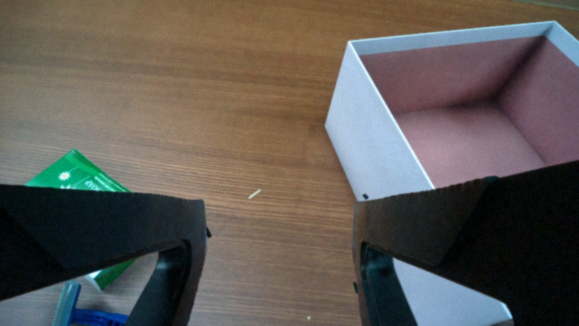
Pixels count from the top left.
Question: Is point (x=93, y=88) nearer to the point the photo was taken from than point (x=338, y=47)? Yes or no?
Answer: Yes

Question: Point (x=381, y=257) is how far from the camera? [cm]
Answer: 7.4 cm

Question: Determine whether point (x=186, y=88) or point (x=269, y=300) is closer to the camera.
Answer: Point (x=269, y=300)

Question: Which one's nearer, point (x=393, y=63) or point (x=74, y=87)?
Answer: Point (x=393, y=63)

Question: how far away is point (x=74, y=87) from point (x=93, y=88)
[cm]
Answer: 1.6 cm

